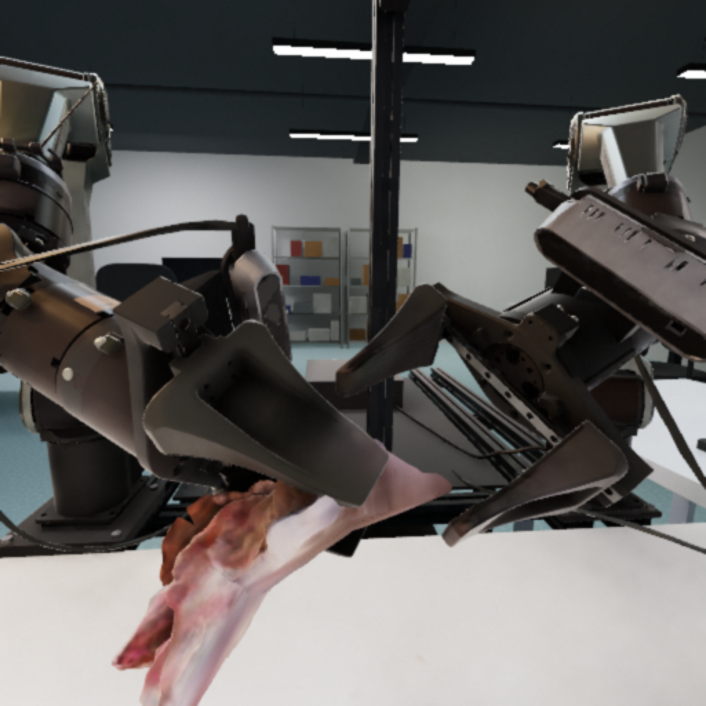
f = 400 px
Need to know if the spot at column 670, row 459 is further from the camera than the ragged reddish-brown scrap @ column 221, row 577. Return a boolean.
true

which one is more distant the spot at column 364, row 703 or the spot at column 342, row 578
spot at column 342, row 578

Compare the depth of the spot at column 549, row 367 and the spot at column 694, row 468. Which is farther?
spot at column 694, row 468

Need depth of the spot at column 447, row 567 from the camera. Measure in cm. Just the number.
38.2

What is the depth value of the spot at column 54, row 436, in cm? Just the number.
40.3

